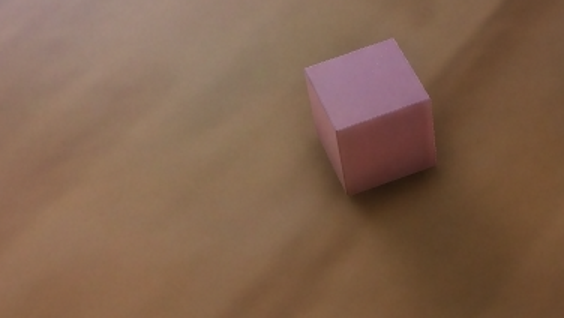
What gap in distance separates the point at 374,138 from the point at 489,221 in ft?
0.138

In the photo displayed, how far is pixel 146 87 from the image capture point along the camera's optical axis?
1.350 feet

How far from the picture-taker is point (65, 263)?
1.196 ft

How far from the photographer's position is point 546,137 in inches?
14.47

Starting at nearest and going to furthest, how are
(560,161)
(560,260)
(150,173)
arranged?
1. (560,260)
2. (560,161)
3. (150,173)

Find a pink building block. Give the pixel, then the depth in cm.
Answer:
(377, 92), 35.0 cm

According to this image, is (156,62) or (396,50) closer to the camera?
(396,50)

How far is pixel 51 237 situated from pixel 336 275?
9.4 centimetres

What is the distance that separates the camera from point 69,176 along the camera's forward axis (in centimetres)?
38.9

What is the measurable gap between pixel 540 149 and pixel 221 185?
0.331 ft

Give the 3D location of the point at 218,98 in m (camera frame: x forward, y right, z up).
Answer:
(0.402, -0.022, 0.021)

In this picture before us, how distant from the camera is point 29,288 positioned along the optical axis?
1.181 ft

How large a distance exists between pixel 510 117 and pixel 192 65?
0.374 ft

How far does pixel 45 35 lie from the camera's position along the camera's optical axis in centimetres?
43.9

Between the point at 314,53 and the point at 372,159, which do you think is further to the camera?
the point at 314,53

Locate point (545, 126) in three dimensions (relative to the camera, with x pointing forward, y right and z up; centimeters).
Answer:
(37.0, 8.3, 1.0)

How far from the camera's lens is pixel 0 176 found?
0.394 metres

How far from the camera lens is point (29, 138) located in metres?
0.404
